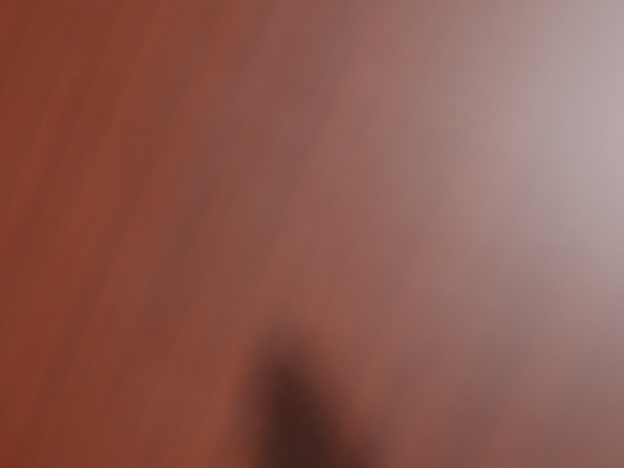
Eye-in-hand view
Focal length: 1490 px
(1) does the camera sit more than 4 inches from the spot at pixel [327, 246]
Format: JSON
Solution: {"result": true}
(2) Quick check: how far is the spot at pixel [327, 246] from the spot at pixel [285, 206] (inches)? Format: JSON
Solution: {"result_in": 0.4}
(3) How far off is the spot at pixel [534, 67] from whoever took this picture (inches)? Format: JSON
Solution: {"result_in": 8.1}
